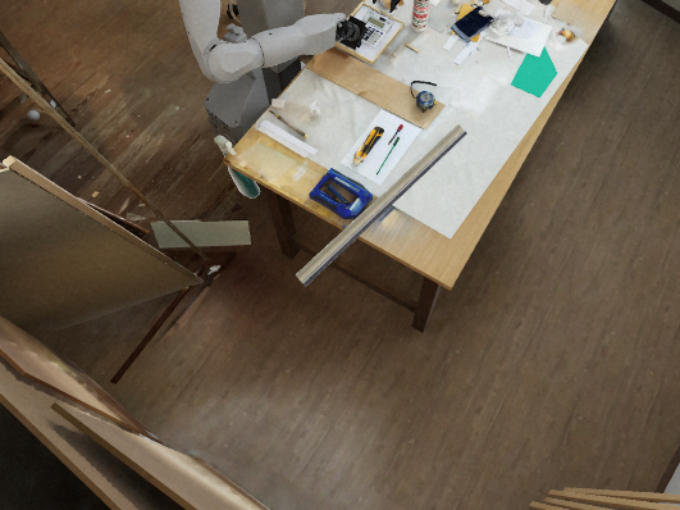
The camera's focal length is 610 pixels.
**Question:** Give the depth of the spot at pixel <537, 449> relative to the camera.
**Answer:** 252 cm

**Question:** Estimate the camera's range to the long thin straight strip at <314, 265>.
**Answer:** 191 cm

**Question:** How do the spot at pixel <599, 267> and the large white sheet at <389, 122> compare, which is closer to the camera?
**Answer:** The large white sheet at <389, 122>

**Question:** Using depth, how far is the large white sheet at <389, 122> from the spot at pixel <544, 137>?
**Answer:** 138 cm

